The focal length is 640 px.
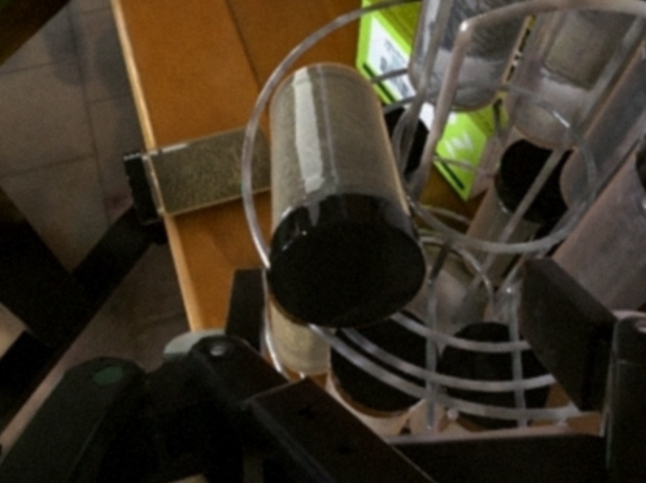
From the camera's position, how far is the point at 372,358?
0.262m

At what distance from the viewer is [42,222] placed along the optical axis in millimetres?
1393

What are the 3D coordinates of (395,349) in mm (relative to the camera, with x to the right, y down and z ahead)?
(30, 44, 265)

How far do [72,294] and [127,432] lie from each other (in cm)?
105.6

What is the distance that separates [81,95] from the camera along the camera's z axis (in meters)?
1.547

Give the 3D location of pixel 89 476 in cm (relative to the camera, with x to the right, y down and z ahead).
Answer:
(-3.3, 3.3, 9.2)

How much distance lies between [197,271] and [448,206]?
0.167m

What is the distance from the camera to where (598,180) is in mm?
207

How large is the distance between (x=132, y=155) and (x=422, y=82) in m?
0.225

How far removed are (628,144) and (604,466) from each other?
4.93 inches

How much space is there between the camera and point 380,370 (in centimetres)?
19.2

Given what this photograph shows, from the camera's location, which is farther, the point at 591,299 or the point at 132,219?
the point at 132,219

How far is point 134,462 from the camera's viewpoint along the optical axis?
0.367 feet

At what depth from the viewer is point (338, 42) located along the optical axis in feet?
1.574

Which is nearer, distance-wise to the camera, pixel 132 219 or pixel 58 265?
pixel 58 265

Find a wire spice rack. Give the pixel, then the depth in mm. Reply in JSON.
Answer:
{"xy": [443, 288], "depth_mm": 385}

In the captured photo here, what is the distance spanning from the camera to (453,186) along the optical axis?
42.6 cm

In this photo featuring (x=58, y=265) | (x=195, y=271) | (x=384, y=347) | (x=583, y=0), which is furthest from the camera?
(x=58, y=265)
